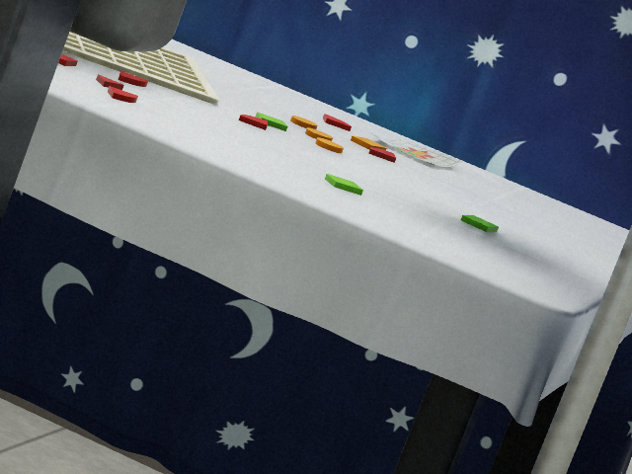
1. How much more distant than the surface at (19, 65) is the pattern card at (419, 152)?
0.72 m
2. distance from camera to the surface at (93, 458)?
3.73 m
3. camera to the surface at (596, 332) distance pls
1.68 m
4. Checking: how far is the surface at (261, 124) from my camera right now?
2.20 m
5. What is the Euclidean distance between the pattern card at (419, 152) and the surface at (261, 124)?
0.27 m
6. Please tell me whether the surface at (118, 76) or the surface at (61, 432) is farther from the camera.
the surface at (61, 432)
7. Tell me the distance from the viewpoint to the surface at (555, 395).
2.42 m
